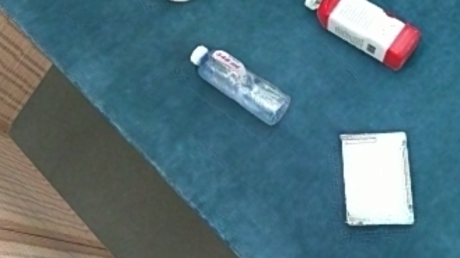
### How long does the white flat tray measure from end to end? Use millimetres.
143 mm

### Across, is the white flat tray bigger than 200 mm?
no

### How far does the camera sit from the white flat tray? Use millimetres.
1009 mm

